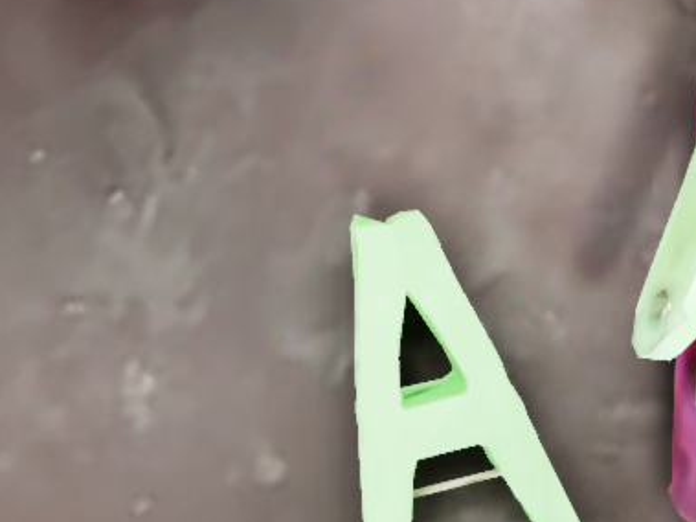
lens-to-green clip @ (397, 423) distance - 11.1 centimetres
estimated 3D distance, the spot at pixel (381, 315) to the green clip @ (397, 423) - 1.2 centimetres
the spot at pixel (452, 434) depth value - 11.1 centimetres
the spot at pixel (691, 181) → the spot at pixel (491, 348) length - 2.7 centimetres
